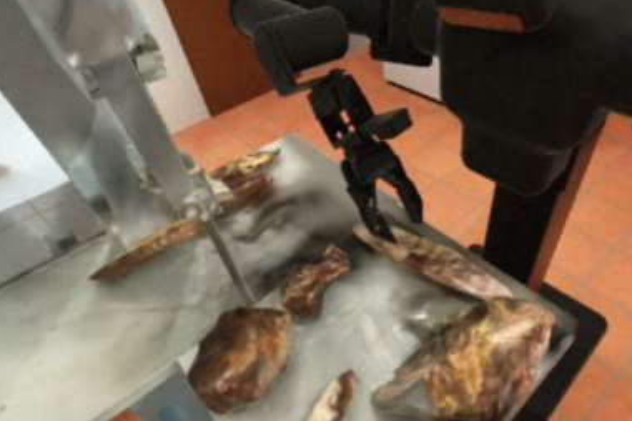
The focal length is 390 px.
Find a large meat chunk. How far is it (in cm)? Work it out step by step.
Pixel: (516, 335)
Edge pixels: (428, 419), (537, 302)
Span in the image = √((537 - 428)² + (419 - 302)²) = 160 px
Physical span ≈ 22.4 cm
Distance = focal length × physical span / span in the image = 390 × 22.4 / 160 = 54.6 cm
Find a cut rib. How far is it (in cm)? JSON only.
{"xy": [436, 262], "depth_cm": 67.7}
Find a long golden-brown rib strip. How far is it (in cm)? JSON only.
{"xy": [155, 245], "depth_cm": 77.8}
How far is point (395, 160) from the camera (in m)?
0.64
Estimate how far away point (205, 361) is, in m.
0.55
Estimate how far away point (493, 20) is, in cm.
47.0
